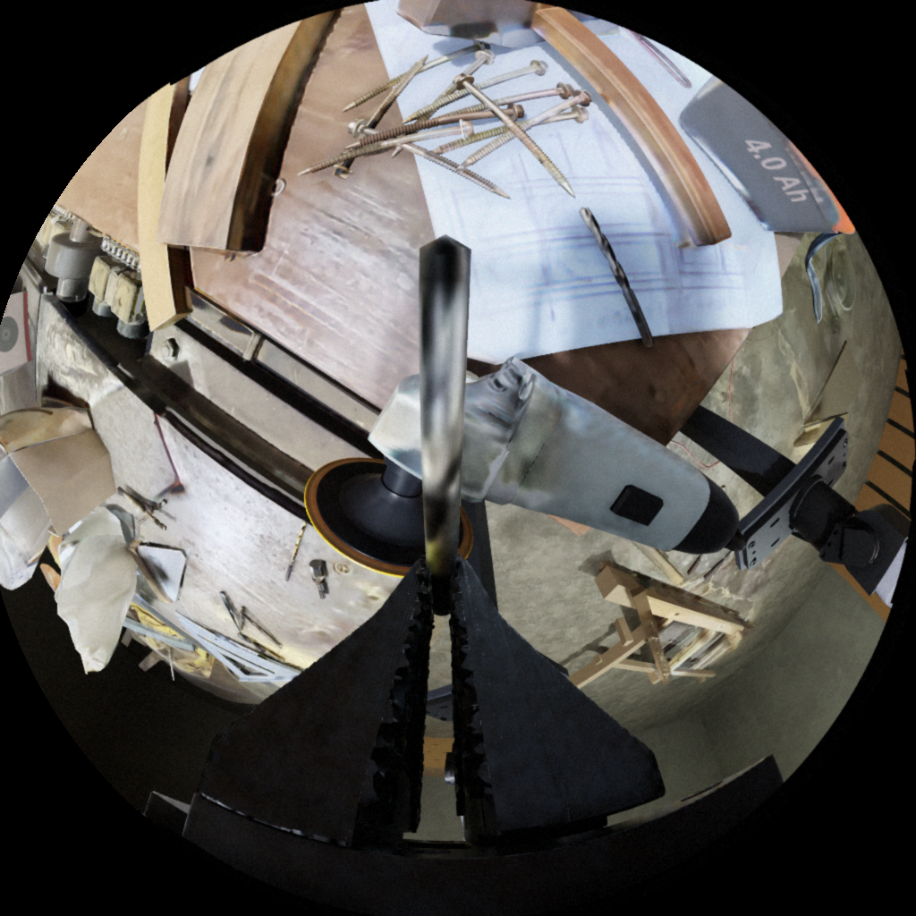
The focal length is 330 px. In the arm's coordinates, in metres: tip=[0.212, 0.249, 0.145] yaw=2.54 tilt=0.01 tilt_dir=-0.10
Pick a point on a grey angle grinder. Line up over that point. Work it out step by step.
Grey angle grinder: pixel (555, 472)
Spot straight below the gripper: (447, 489)
Error right in the image: about 0.046 m
Error up in the image: about 0.009 m
Image right, in the arm's axes = (cos(yaw), sin(yaw)) = (cos(2.54), sin(2.54)) = (-0.824, 0.566)
Image up, in the arm's axes = (-sin(yaw), cos(yaw)) = (-0.566, -0.824)
Move = error right * image right + error up * image up = 0.046 * (-0.824, 0.566) + 0.009 * (-0.566, -0.824) = (-0.043, 0.019) m
Goal = tip + move = (0.212, 0.249) + (-0.043, 0.019) = (0.169, 0.268) m
Length of the move = sqrt((-0.043)^2 + 0.019^2) = 0.047 m
Lined up to begin with (within 0.02 m)? 0.047 >= 0.02, so no
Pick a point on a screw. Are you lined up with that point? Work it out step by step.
Screw: pixel (472, 89)
Spot straight below the gripper: (447, 489)
Error right in the image: about 0.007 m
Error up in the image: about 0.207 m
Image right, in the arm's axes = (cos(yaw), sin(yaw)) = (cos(2.54), sin(2.54)) = (-0.824, 0.566)
Image up, in the arm's axes = (-sin(yaw), cos(yaw)) = (-0.566, -0.824)
Move = error right * image right + error up * image up = 0.007 * (-0.824, 0.566) + 0.207 * (-0.566, -0.824) = (-0.123, -0.167) m
Goal = tip + move = (0.212, 0.249) + (-0.123, -0.167) = (0.089, 0.082) m
Length of the move = sqrt((-0.123)^2 + (-0.167)^2) = 0.207 m
Lined up (within 0.02 m)? 0.207 >= 0.02, so no
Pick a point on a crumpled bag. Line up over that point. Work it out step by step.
Crumpled bag: pixel (114, 566)
Spot straight below the gripper: (447, 489)
Error right in the image: about -0.411 m
Error up in the image: about -0.157 m
Image right, in the arm's axes = (cos(yaw), sin(yaw)) = (cos(2.54), sin(2.54)) = (-0.824, 0.566)
Image up, in the arm's axes = (-sin(yaw), cos(yaw)) = (-0.566, -0.824)
Move = error right * image right + error up * image up = -0.411 * (-0.824, 0.566) + (-0.157) * (-0.566, -0.824) = (0.428, -0.103) m
Goal = tip + move = (0.212, 0.249) + (0.428, -0.103) = (0.640, 0.146) m
Length of the move = sqrt(0.428^2 + (-0.103)^2) = 0.440 m
Lined up to begin with (within 0.02 m)? 0.440 >= 0.02, so no
